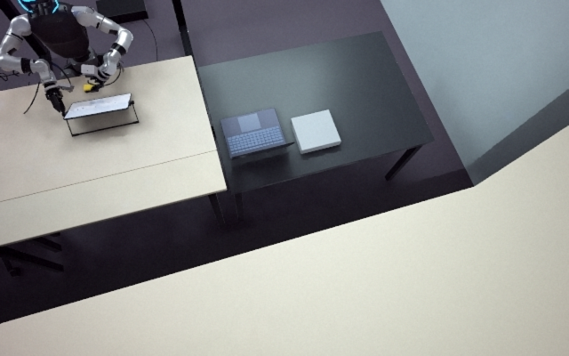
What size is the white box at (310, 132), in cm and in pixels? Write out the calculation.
Real size ≈ 22.4 cm
Opposite edges: (295, 136), (335, 126)
Apparent size = √((335 − 295)² + (136 − 126)²) = 41 px
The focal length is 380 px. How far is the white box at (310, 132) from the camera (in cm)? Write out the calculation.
Distance = focal length × real size ÷ apparent size = 380 × 22.4 ÷ 41 = 207.6 cm
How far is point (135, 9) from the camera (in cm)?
299.8
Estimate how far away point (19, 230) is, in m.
1.647
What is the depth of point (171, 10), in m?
3.139
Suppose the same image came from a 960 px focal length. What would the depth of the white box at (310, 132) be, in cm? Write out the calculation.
Distance = focal length × real size ÷ apparent size = 960 × 22.4 ÷ 41 = 524.5 cm
